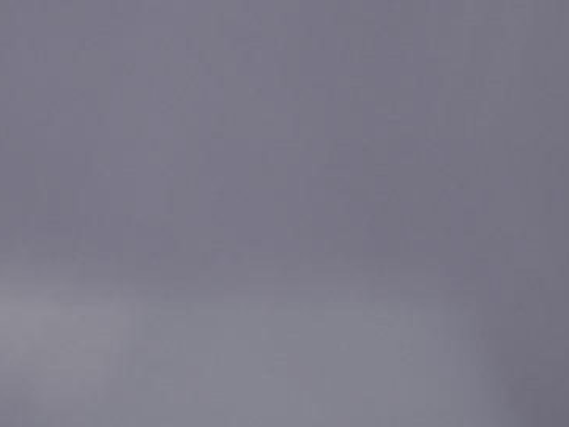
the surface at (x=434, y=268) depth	3.4 inches
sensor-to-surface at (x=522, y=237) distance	3.4 inches
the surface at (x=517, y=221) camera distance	3.4 inches
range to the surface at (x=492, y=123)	3.3 inches
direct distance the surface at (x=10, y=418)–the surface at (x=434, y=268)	0.9 inches
